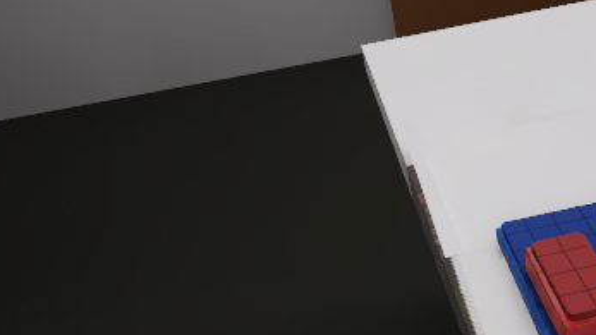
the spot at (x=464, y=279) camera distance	16.5 in
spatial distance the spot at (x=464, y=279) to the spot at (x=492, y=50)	12.9 in
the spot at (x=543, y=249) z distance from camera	14.6 in
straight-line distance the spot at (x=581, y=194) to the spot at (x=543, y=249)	4.3 in
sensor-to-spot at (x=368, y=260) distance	66.9 in
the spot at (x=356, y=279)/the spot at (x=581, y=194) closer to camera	The spot at (x=581, y=194)
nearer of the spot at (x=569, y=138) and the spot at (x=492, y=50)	The spot at (x=569, y=138)
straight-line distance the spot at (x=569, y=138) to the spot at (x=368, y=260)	47.1 in
